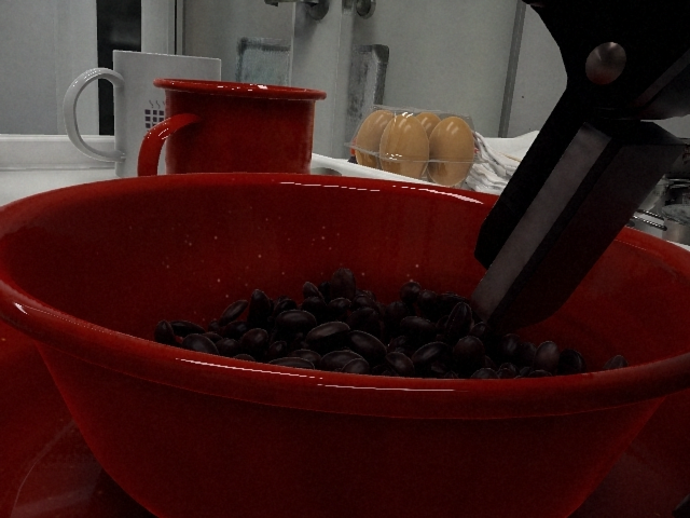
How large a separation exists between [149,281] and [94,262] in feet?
0.070

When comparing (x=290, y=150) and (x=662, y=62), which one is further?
(x=290, y=150)

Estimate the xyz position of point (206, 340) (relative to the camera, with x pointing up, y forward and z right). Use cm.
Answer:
(-2.0, 16.1, -3.4)

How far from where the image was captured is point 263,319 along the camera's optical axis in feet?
0.588

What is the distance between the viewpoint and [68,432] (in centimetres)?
16.1

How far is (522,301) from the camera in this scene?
105 mm

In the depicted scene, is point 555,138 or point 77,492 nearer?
point 555,138

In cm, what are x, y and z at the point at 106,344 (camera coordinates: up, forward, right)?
(-1.1, 8.2, -3.0)

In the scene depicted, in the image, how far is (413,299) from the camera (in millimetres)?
210

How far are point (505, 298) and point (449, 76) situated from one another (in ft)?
4.520

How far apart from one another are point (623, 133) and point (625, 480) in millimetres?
101

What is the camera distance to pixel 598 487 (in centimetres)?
15.4

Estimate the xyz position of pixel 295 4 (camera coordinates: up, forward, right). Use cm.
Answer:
(59.0, 151.7, -11.4)

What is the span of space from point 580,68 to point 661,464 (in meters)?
0.121

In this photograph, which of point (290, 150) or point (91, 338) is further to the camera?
point (290, 150)

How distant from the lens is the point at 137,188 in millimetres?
192

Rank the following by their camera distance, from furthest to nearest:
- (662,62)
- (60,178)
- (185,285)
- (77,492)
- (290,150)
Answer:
1. (60,178)
2. (290,150)
3. (185,285)
4. (77,492)
5. (662,62)

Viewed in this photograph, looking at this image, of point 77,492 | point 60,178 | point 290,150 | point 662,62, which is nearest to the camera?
point 662,62

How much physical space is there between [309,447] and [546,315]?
0.170 feet

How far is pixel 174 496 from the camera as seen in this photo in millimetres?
107

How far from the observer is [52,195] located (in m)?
0.164

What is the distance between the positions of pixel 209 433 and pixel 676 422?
140 mm

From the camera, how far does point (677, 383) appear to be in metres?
0.088
